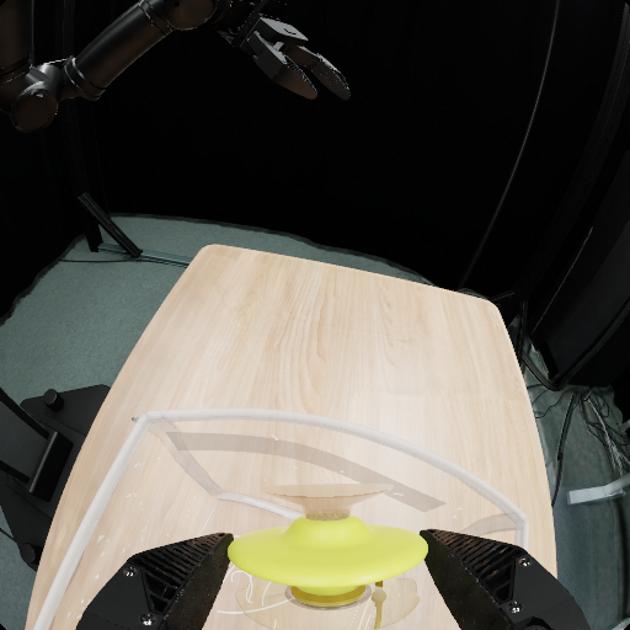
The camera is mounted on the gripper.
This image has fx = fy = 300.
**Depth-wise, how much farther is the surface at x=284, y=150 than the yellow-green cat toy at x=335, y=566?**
139.6 centimeters more distance.

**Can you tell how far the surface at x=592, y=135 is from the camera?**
Roughly 72.2 centimeters from the viewpoint.

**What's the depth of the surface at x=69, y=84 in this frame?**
It's about 22.7 centimeters away.

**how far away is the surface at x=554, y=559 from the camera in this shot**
It's 21.1 centimeters away.

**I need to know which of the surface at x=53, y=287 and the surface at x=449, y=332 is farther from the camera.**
The surface at x=53, y=287, it's more distant.

